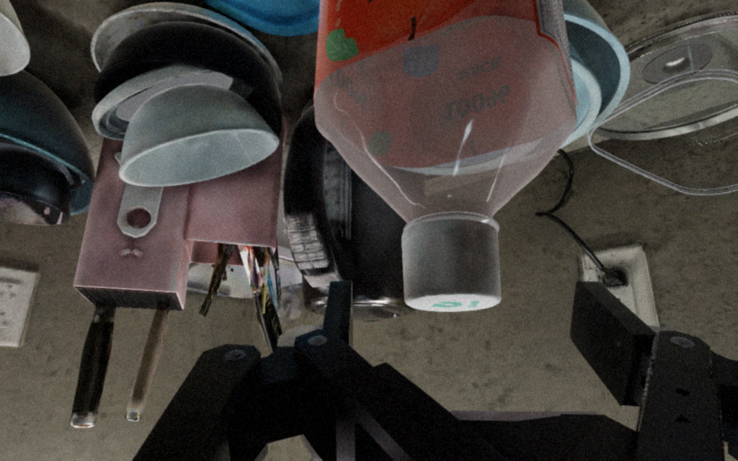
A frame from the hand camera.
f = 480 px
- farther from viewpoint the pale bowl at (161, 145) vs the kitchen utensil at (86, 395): kitchen utensil
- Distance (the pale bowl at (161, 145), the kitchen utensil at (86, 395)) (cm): 29.2
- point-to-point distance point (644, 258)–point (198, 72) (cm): 52.4
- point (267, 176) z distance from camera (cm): 57.0
